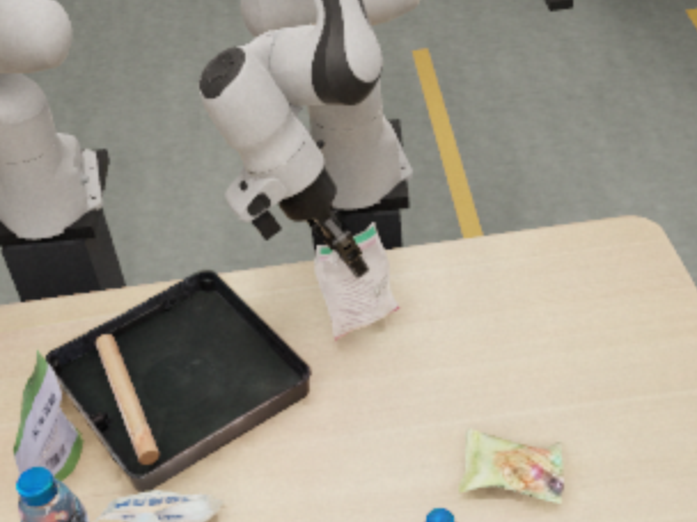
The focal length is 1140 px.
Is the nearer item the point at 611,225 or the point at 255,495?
the point at 255,495

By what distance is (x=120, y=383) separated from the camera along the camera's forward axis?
1514 mm

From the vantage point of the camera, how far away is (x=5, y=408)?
154.1 cm

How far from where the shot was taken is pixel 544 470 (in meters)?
1.375

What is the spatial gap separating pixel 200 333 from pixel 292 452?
0.256 metres

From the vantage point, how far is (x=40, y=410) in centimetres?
135.5

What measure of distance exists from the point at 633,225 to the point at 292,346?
1.762 ft

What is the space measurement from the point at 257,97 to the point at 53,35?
40.4 cm

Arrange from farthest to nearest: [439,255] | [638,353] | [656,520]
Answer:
1. [439,255]
2. [638,353]
3. [656,520]

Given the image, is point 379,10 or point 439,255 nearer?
point 379,10

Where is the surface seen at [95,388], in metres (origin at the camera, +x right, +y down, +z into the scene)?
(-0.350, 0.176, 1.548)

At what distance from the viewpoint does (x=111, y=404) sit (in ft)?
5.003

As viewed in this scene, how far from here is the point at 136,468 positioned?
1440mm

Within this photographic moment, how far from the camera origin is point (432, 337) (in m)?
1.574

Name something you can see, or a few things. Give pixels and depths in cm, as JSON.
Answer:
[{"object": "wooden rolling pin", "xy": [136, 433], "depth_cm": 144.9}, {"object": "green snack bag", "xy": [539, 477], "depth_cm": 136.7}, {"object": "black tray", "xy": [212, 362], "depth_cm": 156.7}]

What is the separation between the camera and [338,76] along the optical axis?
4.305 ft

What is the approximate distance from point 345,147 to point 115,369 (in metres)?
0.475

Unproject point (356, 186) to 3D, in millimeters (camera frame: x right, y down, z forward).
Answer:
(11, -113, 1743)
